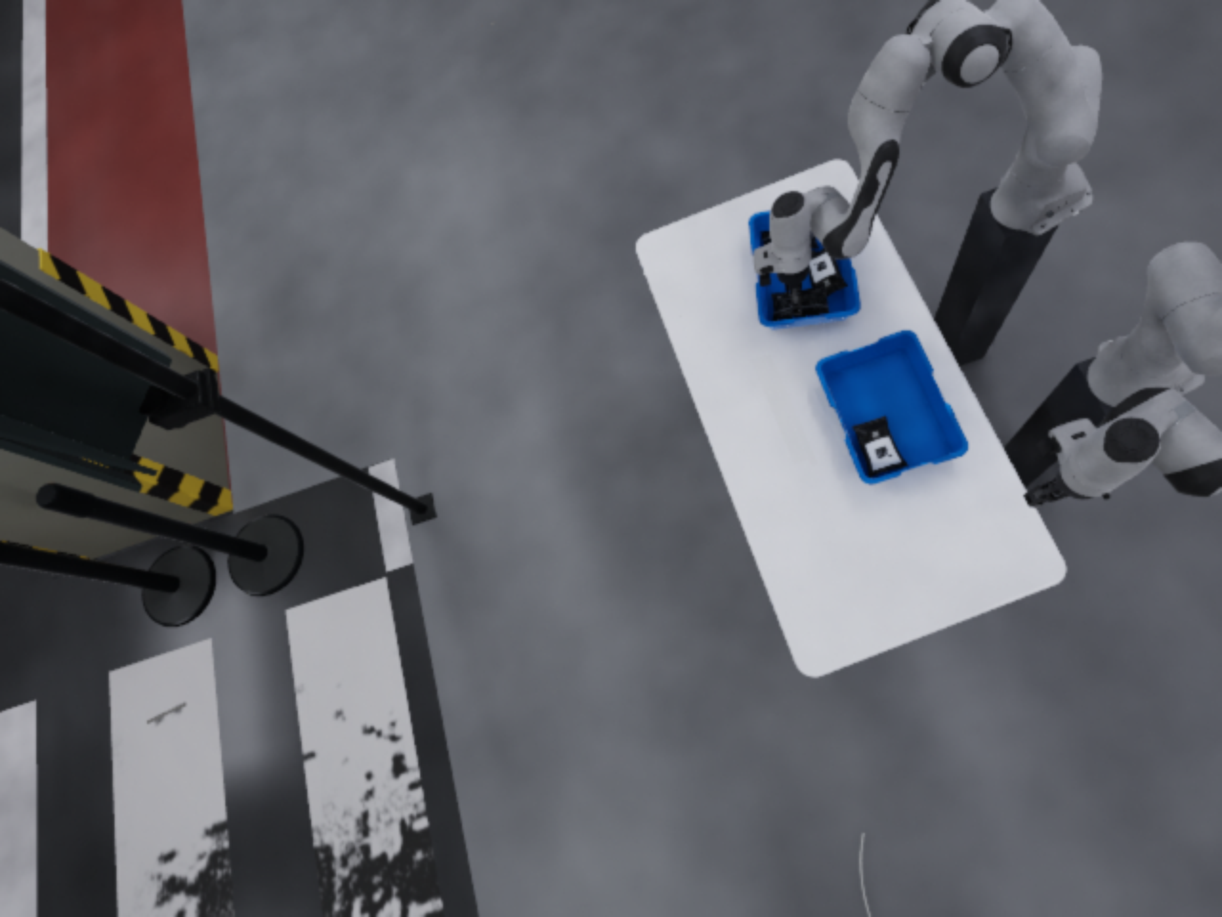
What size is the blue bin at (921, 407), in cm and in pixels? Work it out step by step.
Physical span ≈ 30.9 cm
Edge pixels: (866, 346), (917, 467)
Span in the image = √((917 - 866)² + (467 - 346)²) = 131 px
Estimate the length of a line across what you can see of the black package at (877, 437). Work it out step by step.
Physical span ≈ 12.4 cm
Edge pixels: (871, 420), (888, 469)
Span in the image = √((888 - 871)² + (469 - 420)²) = 52 px
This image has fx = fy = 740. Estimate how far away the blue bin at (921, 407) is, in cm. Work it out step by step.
Distance = focal length · physical span / span in the image = 740 · 30.9 / 131 = 174.5 cm
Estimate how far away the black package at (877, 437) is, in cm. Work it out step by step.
Distance = focal length · physical span / span in the image = 740 · 12.4 / 52 = 176.5 cm
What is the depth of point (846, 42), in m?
3.079
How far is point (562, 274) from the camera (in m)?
3.023
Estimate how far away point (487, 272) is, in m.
3.099
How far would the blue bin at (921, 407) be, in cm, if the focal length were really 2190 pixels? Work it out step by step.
Distance = focal length · physical span / span in the image = 2190 · 30.9 / 131 = 516.6 cm
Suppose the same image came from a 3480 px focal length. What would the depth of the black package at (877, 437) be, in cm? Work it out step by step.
Distance = focal length · physical span / span in the image = 3480 · 12.4 / 52 = 829.8 cm
